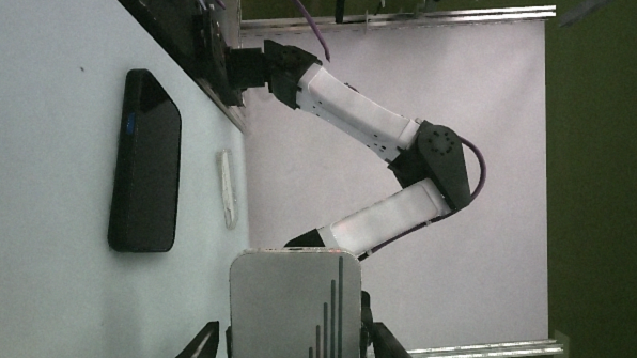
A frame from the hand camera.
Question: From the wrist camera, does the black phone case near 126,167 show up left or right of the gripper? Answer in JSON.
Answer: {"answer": "left"}

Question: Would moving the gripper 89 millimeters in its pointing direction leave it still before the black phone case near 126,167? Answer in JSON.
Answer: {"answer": false}

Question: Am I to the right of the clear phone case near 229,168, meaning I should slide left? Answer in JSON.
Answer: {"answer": true}

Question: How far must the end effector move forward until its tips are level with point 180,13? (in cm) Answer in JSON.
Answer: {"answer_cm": 18.5}

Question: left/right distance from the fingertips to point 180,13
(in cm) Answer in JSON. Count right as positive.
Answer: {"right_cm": -14.0}

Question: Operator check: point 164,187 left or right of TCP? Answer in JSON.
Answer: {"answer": "left"}

